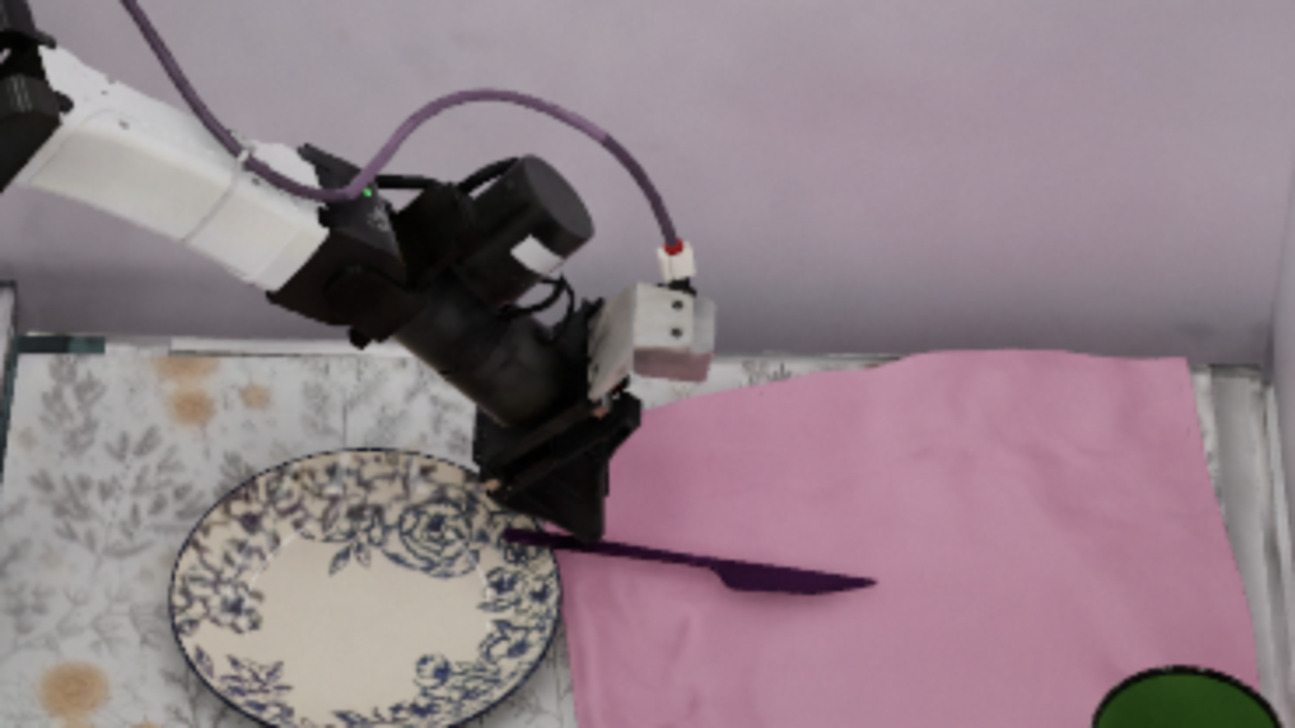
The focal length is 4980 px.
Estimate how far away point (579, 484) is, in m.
2.717
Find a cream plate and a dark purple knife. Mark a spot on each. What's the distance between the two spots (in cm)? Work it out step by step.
Cream plate: at (428, 642), depth ≈ 275.6 cm
Dark purple knife: at (803, 586), depth ≈ 279.1 cm
Difference across the image ≈ 21.1 cm
Depth difference = 279.1 - 275.6 = 3.5 cm
Distance = sqrt(difference across the image^2 + depth difference^2) = sqrt(21.1^2 + 3.5^2) = 21.4 cm
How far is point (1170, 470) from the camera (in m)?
2.869
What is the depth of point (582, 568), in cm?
279.5
